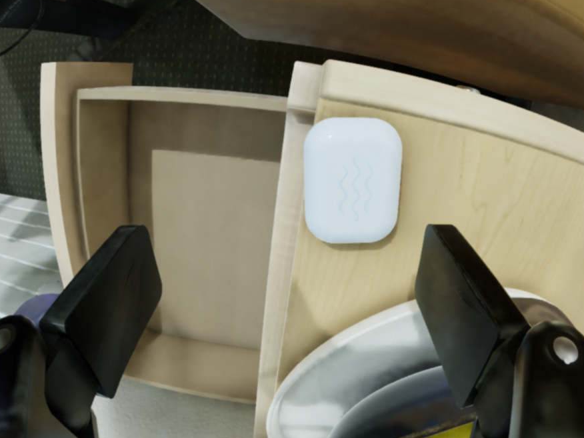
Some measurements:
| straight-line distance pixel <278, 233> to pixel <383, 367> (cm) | 11.4 |
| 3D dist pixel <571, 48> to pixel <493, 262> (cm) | 21.3 |
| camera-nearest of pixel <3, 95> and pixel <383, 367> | pixel <383, 367> |
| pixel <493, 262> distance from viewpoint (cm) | 17.9 |
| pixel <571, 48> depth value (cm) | 19.2 |
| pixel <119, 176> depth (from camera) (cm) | 33.0 |
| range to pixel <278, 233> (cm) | 21.0 |
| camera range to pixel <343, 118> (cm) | 13.9 |
